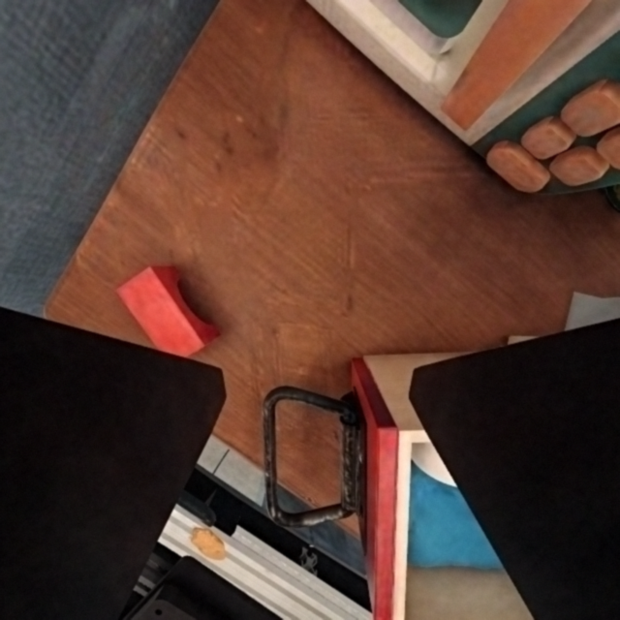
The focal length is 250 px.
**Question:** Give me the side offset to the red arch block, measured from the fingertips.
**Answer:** 10.1 centimetres to the left.

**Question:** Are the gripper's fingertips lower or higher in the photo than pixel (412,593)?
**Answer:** The gripper's fingertips are higher in the photo.

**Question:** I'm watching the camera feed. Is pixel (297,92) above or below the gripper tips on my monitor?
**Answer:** Pixel (297,92) appears above the gripper tips in the image.

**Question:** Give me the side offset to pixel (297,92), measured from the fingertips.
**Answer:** 1.0 centimetres to the left.

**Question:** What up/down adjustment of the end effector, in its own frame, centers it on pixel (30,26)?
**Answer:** It's 14.7 centimetres up in the gripper's frame.

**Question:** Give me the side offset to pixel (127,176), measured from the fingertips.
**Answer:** 12.8 centimetres to the left.

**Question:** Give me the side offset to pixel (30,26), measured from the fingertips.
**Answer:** 16.5 centimetres to the left.

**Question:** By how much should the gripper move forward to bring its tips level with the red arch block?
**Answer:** Close to 8.1 centimetres.

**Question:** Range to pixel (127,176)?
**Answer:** Roughly 17.1 centimetres.

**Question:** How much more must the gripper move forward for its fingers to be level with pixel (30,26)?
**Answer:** Something like 13.5 centimetres.

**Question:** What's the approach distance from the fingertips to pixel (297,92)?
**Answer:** Approx. 13.7 centimetres.

